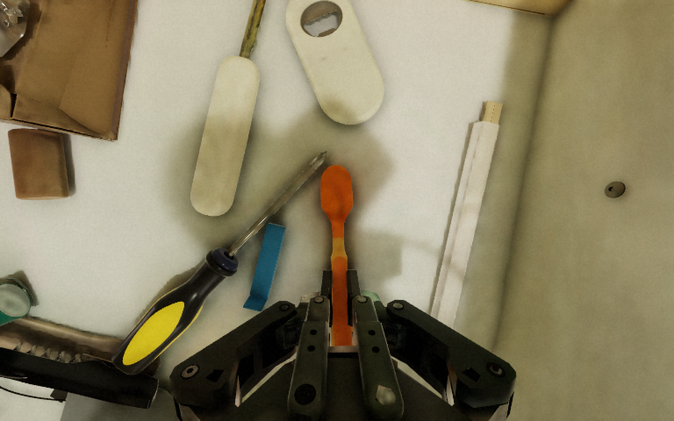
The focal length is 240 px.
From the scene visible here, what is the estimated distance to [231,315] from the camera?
18.3 centimetres

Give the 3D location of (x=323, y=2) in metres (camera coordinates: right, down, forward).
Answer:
(-0.010, -0.149, 0.172)

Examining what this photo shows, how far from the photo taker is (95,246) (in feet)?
0.59

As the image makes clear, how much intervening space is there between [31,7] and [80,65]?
0.03 metres

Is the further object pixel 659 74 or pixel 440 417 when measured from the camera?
pixel 659 74

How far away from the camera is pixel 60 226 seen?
7.06 inches

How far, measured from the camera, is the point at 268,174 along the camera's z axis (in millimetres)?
182

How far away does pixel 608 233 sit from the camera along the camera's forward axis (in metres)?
0.12

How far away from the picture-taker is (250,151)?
0.597 feet

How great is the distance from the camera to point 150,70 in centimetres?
17.9

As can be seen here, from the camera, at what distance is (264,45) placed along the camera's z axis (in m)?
0.18

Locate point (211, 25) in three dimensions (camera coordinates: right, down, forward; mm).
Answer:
(-94, -138, 180)

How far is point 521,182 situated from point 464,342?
0.14 metres

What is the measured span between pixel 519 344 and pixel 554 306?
40mm

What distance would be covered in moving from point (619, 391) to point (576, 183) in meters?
0.11

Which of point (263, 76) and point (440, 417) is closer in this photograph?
point (440, 417)

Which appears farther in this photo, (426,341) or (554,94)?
(554,94)
